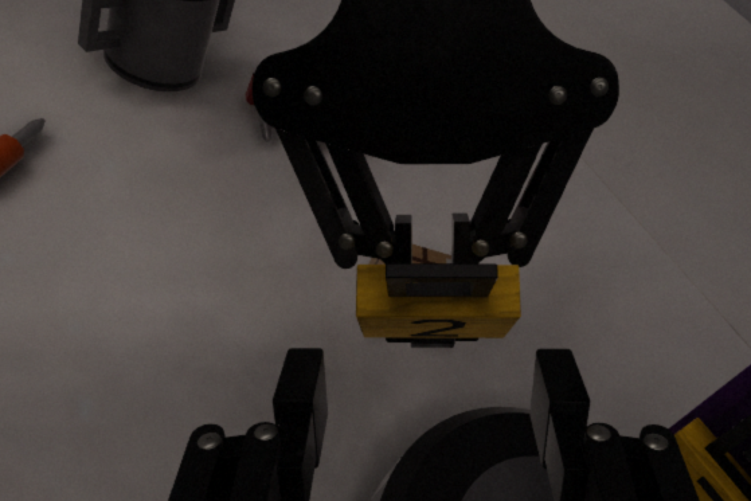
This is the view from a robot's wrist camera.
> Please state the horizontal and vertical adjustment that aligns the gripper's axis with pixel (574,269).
10.1 centimeters to the right, 13.2 centimeters down
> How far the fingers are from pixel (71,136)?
About 29.0 centimeters
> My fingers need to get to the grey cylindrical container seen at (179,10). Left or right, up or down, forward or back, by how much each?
12.8 centimeters to the left, 3.0 centimeters up, 27.6 centimeters forward
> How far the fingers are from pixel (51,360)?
About 19.4 centimeters
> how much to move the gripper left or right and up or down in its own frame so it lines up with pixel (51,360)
14.7 centimeters to the left, 7.2 centimeters down
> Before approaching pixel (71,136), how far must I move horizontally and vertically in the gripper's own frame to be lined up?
17.8 centimeters to the left, 2.3 centimeters down
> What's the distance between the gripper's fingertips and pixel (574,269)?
About 32.8 centimeters
